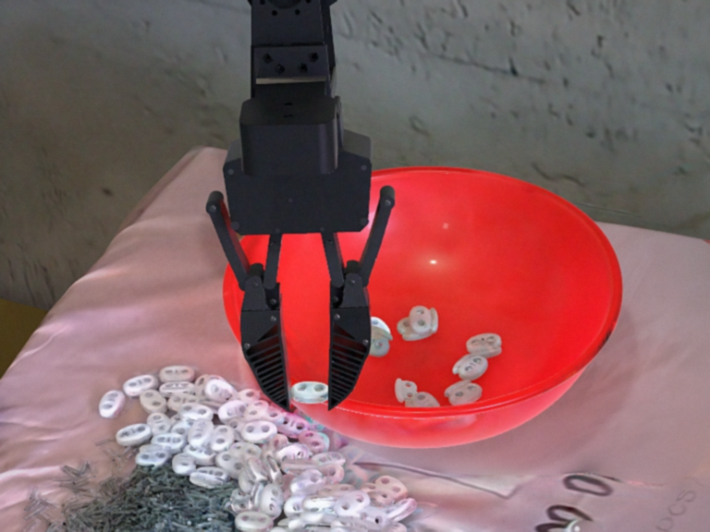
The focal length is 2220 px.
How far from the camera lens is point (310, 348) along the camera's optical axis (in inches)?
57.56

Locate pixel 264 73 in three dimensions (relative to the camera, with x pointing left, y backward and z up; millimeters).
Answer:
(47, -1169, 101)

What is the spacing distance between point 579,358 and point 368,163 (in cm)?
21.7

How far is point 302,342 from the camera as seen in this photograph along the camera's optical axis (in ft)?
4.799

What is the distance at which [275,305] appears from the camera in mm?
1254

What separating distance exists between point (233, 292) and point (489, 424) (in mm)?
192

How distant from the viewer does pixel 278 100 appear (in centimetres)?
114.1

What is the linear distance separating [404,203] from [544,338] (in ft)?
0.462

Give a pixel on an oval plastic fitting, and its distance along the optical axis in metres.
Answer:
(314, 396), 1.275 metres

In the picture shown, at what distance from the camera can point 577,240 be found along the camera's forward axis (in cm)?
146.2

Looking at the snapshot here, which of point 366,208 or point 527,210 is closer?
point 366,208

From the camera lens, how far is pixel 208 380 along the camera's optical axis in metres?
1.432

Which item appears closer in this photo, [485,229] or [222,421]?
[222,421]

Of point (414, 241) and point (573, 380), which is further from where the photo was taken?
point (414, 241)

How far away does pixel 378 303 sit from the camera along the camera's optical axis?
59.08 inches

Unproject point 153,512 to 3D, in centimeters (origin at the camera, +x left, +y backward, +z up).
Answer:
(12.0, -132.5, -14.7)

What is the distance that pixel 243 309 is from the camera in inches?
49.02

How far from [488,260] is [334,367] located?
0.279 meters
